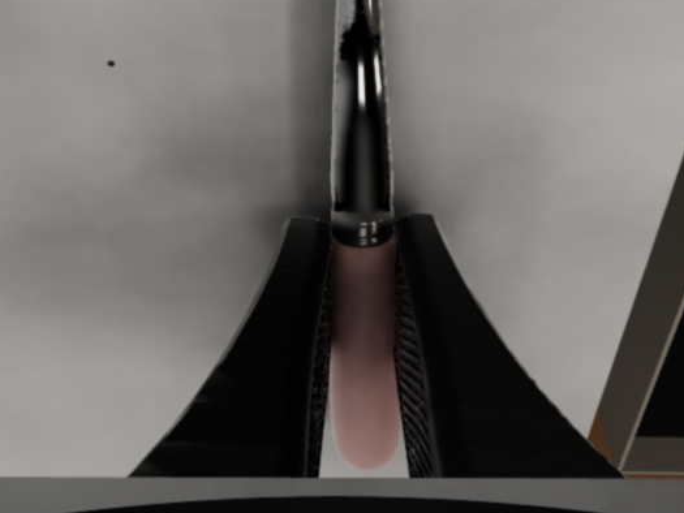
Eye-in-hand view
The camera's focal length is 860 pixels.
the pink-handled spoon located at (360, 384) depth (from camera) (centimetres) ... 14.3
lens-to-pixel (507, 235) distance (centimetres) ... 14.3
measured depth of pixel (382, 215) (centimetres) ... 12.2
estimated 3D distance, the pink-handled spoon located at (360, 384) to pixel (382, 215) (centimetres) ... 3.4
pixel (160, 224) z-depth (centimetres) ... 14.0
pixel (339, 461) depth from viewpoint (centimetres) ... 18.8
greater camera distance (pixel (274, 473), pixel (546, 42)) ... pixel (546, 42)
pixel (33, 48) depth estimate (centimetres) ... 11.8
